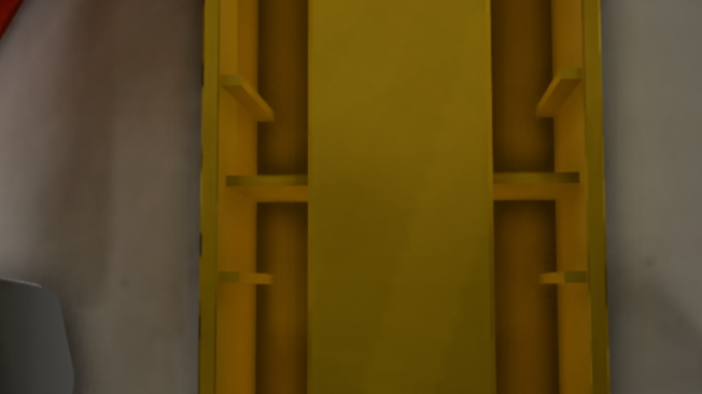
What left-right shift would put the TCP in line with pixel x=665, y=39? 27 mm right.
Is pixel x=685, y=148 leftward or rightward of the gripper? Right.
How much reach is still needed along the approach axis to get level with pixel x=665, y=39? 23 mm.
